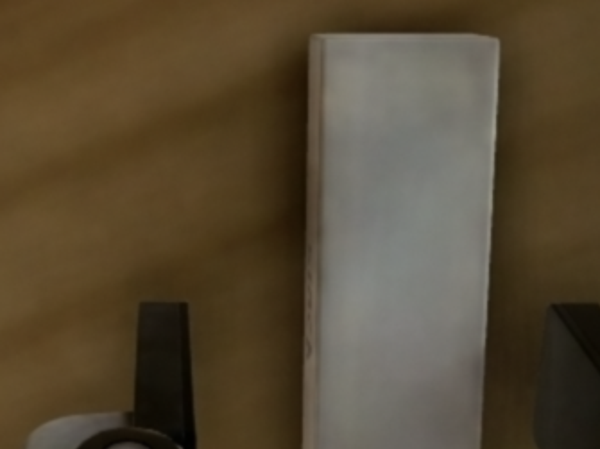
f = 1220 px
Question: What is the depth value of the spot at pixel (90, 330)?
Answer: 17.7 cm

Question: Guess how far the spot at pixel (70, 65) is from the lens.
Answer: 16.9 cm

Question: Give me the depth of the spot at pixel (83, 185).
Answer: 17.2 cm

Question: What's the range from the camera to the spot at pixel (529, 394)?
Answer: 18.6 cm

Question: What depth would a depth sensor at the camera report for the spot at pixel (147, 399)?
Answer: 13.4 cm

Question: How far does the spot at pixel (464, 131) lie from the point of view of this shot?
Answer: 16.2 cm

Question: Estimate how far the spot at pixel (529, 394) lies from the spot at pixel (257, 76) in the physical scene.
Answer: 6.3 cm

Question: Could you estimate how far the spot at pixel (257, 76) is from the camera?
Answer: 17.2 cm

